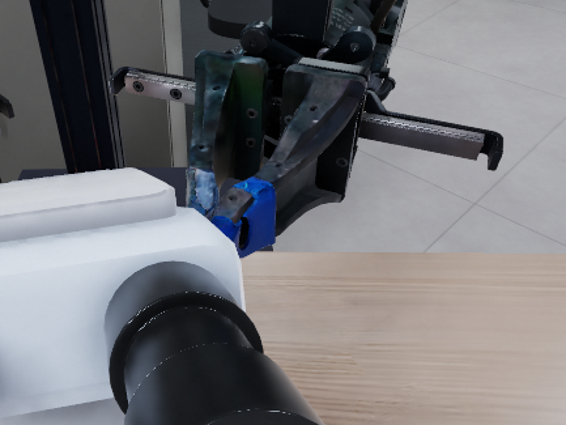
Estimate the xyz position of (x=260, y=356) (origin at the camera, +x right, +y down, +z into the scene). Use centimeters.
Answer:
(-0.4, 2.3, 8.9)

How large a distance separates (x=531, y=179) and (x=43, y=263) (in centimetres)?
206.2

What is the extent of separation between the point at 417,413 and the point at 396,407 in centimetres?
1.6

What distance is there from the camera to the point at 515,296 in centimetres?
62.2

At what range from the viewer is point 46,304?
118 millimetres

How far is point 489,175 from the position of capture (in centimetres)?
201.2

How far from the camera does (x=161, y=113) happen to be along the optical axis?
1178mm

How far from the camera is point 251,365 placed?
8.3 cm

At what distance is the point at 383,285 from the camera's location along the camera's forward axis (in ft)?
2.016

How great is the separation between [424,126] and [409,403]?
35.0cm

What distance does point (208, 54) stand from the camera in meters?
0.217

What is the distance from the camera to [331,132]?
0.677 feet

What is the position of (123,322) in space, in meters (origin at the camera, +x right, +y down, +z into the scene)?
(-0.032, 0.022, 0.105)

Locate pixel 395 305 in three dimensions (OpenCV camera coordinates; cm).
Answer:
(10.2, 9.1, 59.7)

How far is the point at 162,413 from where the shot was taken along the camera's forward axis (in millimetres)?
74

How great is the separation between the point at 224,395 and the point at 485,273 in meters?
0.604
